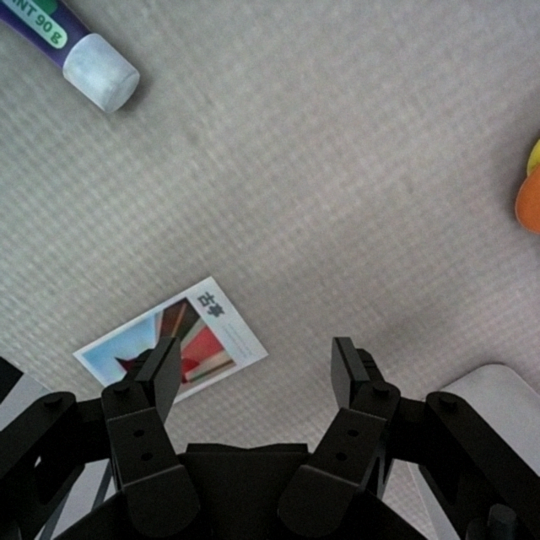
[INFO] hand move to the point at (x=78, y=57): Left 104mm, then up 137mm, then forward 101mm.
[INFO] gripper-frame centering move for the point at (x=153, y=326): Left 93mm, then down 57mm.
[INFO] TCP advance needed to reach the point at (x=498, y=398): 150mm.
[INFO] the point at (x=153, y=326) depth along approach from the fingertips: 163mm.
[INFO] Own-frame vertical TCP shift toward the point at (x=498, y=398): Down.
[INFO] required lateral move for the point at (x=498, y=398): Right.
